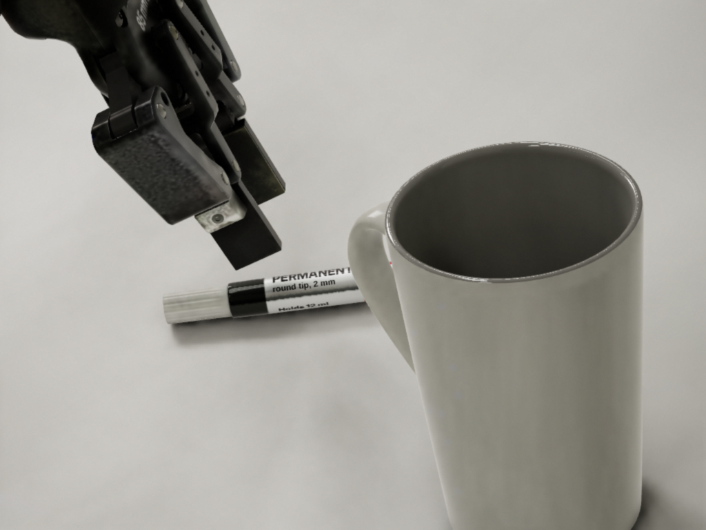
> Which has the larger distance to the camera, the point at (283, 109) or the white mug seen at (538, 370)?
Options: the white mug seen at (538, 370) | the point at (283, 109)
the point at (283, 109)
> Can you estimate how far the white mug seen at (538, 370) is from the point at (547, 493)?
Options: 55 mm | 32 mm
55 mm
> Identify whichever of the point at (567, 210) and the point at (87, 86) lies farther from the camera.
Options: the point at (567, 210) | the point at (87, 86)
the point at (87, 86)
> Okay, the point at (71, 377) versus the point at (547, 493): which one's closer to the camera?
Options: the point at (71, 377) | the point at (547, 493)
the point at (547, 493)
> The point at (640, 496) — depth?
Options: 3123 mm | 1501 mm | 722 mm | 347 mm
722 mm
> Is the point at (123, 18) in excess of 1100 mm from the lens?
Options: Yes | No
No
